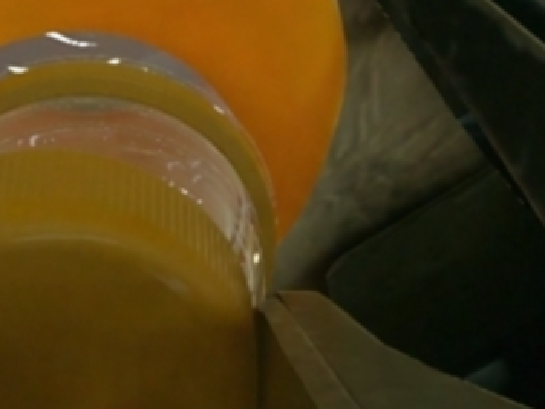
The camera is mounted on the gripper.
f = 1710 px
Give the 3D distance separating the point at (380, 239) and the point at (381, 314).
About 2.4 cm.
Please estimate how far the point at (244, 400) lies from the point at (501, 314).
About 10.3 cm.
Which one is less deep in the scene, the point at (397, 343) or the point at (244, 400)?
The point at (244, 400).
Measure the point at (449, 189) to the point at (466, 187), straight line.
About 1.0 cm.
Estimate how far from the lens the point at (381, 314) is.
About 27.6 cm.
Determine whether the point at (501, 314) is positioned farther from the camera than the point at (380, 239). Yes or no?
No.
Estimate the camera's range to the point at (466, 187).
About 29.4 cm.
